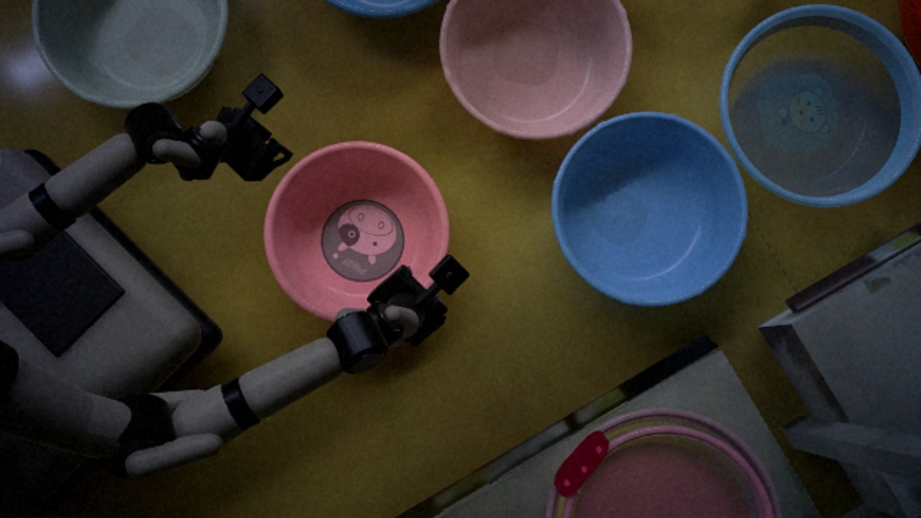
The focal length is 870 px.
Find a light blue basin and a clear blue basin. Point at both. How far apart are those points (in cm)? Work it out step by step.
Light blue basin: at (651, 222), depth ≈ 164.4 cm
Clear blue basin: at (848, 84), depth ≈ 167.6 cm
Gap across the image ≈ 47.3 cm
Depth gap = 167.6 − 164.4 = 3.2 cm
Total distance = √(gap across the image² + depth gap²) = √(47.3² + 3.2²) = 47.4 cm
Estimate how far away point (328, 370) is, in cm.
105.9
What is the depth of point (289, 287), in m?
1.50
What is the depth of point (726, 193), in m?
1.57
